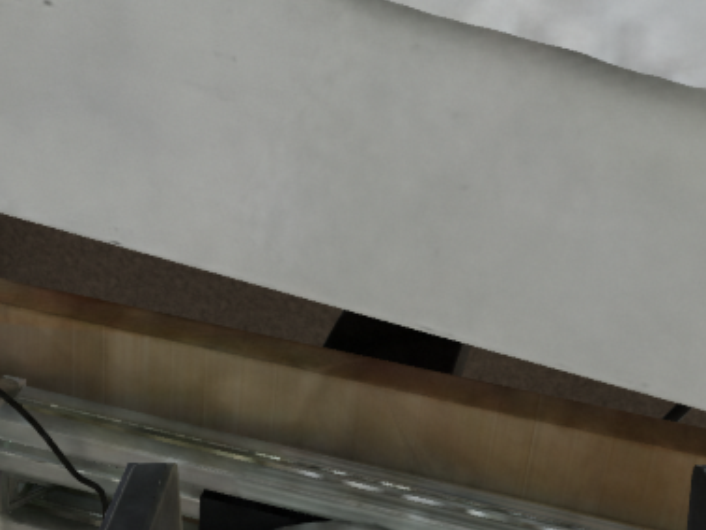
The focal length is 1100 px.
Q1. Along the viewing direction, how far away is the point at (290, 215)? Give it in millimeters. Return JSON.
A1. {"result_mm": 320}

Q2. The point at (572, 478) is how far from the camera? Give it in millimeters. Return JSON.
A2. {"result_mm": 608}

Q3. Please compute the straight-line distance between the point at (607, 159) and the point at (290, 215). Give it in millimeters. Return JSON.
A3. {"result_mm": 92}

Q4. Quick one: depth of the point at (333, 364)? Give it in millimeters. Return JSON.
A4. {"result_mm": 630}

Q5. Camera distance of the point at (607, 159)? Give it in millimeters. Return JSON.
A5. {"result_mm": 289}

Q6. Give me the range from the camera to the point at (544, 370). Give it in millimeters. Return JSON.
A6. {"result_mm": 1559}

